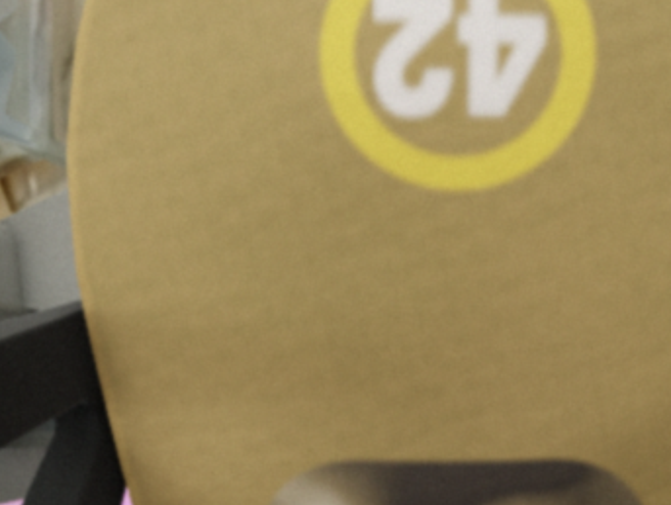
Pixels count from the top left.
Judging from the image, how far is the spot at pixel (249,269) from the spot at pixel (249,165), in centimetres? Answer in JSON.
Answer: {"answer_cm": 1.0}
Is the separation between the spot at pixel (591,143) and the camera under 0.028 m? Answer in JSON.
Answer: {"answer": false}
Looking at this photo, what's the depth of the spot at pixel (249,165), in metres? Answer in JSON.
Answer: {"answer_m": 0.070}
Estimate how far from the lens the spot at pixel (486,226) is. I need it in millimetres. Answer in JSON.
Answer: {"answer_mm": 68}
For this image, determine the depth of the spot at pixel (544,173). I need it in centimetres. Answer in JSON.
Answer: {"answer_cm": 6.6}
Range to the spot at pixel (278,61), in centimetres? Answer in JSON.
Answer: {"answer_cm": 6.7}
